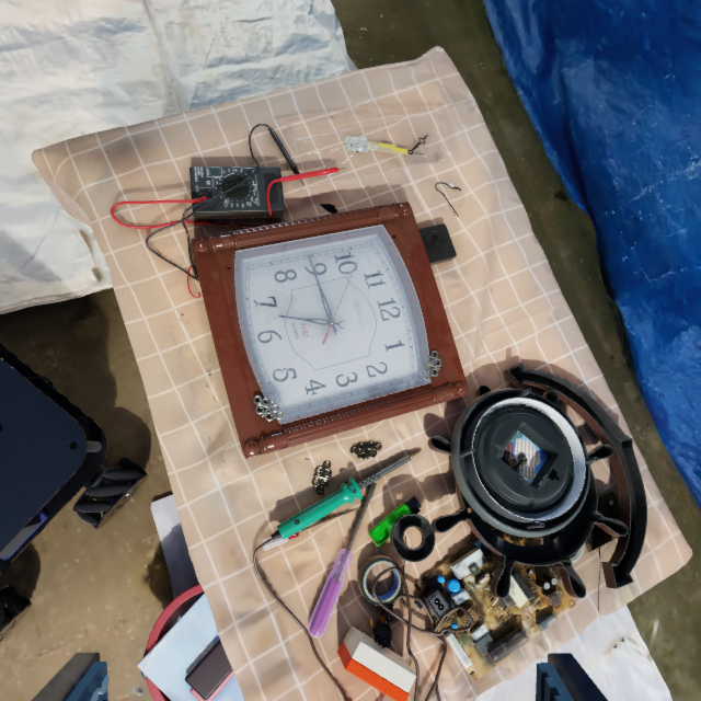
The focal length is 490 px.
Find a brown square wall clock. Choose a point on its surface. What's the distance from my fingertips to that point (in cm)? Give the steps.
Where the fingertips would meet: at (326, 663), depth ≈ 11.4 cm
Brown square wall clock: at (296, 306), depth ≈ 65.7 cm
Ahead = object depth - fingertip depth = 65.7 - 11.4 = 54.3 cm
Right of the fingertips ≈ -6.7 cm
Down from the fingertips ≈ -13.2 cm
Distance = √(ahead² + right² + down²) = √(54.3² + (-6.7)² + (-13.2)²) = 56.3 cm
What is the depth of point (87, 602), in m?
1.045
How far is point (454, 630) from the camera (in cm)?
62.4
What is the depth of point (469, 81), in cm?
153.0
